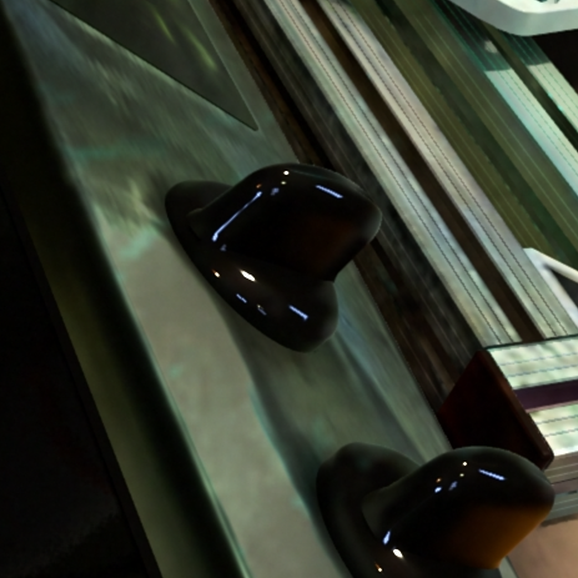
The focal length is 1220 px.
How far back from the lens is the spot at pixel (423, 99)?
I'd estimate 19.0 inches.
How far back from the lens is the spot at pixel (360, 466)?
I'd estimate 8.6 inches.
How far back from the lens is the stove knob seen at (408, 519)?
I'd estimate 8.0 inches.
How far back from the lens is the spot at pixel (182, 110)?
I'd estimate 12.1 inches.
How far back from the lens is the spot at pixel (115, 292)?
I'd estimate 8.3 inches.
How far back from the lens is the spot at pixel (86, 205)?
I'd estimate 8.8 inches.
At what distance from the camera does the spot at pixel (340, 501) appear?
It's 8.3 inches away.
